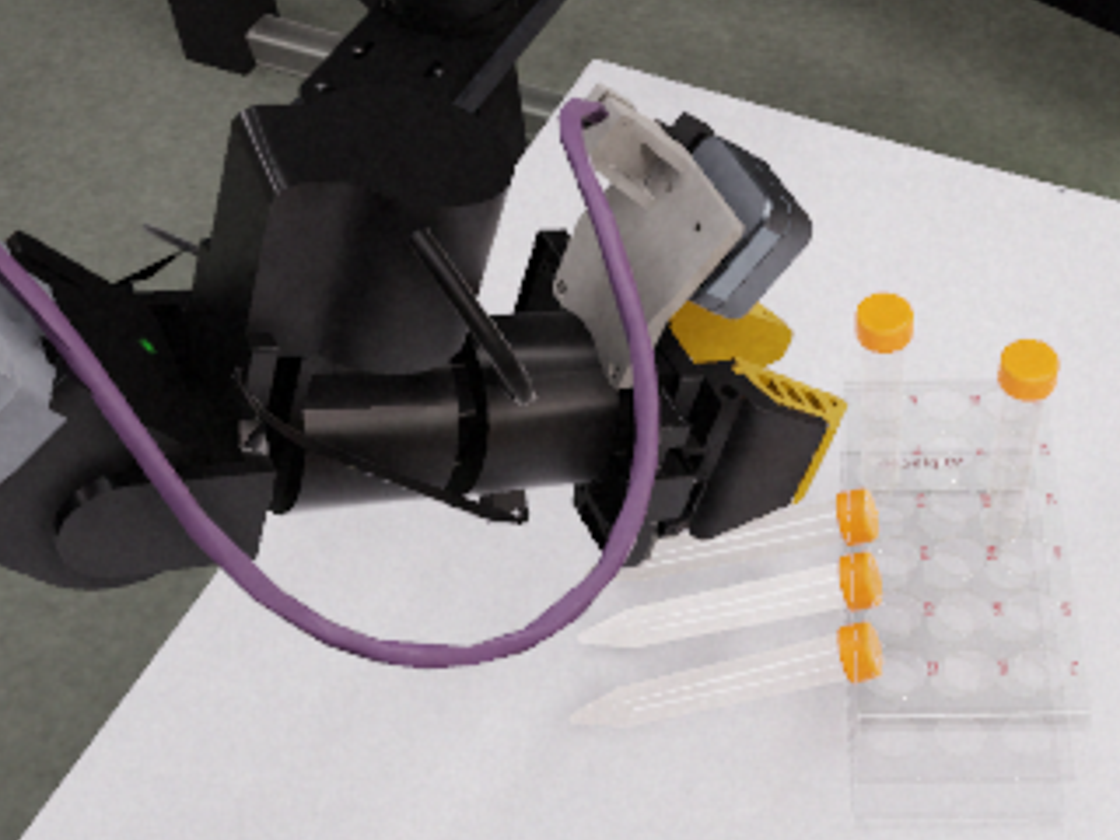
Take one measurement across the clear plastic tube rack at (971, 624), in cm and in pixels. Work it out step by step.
True span ≈ 17.0 cm
Edge pixels: (957, 382), (972, 828)
Apparent span = √((972 − 957)² + (828 − 382)²) = 446 px
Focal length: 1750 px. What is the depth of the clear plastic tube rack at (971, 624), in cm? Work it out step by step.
Distance from the camera = focal length × true span ÷ apparent span = 1750 × 17.0 ÷ 446 = 66.7 cm
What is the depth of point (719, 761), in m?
0.649
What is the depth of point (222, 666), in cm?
66.9
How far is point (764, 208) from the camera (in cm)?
51.7
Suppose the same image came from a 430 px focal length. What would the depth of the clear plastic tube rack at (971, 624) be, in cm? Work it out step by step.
Distance from the camera = focal length × true span ÷ apparent span = 430 × 17.0 ÷ 446 = 16.4 cm
